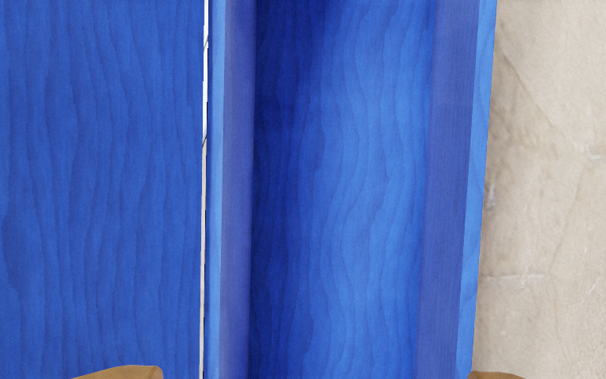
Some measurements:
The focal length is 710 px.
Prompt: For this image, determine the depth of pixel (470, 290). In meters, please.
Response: 0.171 m

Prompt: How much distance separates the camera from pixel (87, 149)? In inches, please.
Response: 5.3 in

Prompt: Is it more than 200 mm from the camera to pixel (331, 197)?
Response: Yes

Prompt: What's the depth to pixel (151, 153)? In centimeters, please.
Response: 15.0 cm

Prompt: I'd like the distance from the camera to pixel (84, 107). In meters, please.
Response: 0.133 m

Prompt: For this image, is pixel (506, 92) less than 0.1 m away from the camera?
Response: No

